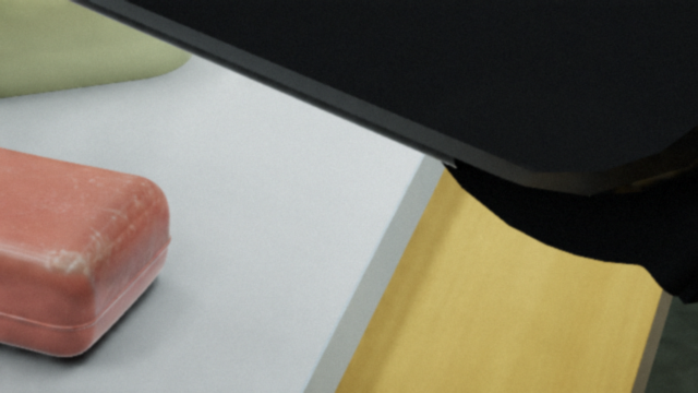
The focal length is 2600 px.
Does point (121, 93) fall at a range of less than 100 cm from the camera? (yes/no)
Yes.
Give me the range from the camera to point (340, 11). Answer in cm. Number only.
40.7
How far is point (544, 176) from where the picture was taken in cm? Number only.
38.6
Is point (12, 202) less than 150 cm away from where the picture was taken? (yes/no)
Yes.
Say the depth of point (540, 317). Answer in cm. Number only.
69.3
